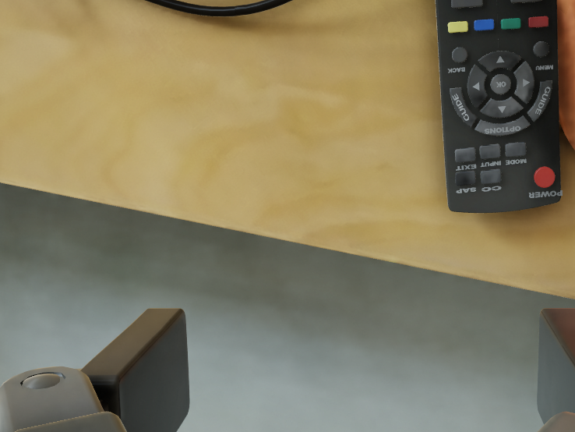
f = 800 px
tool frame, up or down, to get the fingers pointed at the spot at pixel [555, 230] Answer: Down
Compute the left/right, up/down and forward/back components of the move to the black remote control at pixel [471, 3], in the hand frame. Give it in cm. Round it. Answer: Right 3 cm / up 8 cm / forward 17 cm
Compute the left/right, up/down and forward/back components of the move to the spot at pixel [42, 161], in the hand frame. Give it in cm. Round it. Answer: Left 15 cm / up 1 cm / forward 19 cm
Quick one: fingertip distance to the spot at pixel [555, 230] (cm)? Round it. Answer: 21 cm
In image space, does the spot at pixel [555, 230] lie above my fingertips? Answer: Yes
